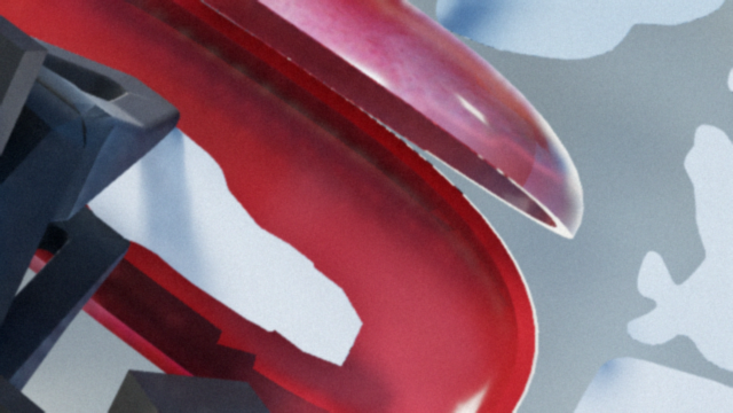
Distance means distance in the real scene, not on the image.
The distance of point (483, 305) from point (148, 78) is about 96 millimetres.
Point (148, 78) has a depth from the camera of 487 millimetres.
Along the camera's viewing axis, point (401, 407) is 453 millimetres out.
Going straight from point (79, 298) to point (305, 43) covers 76 millimetres.
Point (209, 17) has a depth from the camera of 465 millimetres.
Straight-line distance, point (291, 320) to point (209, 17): 75 millimetres.
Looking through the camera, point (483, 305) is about 447 millimetres away.
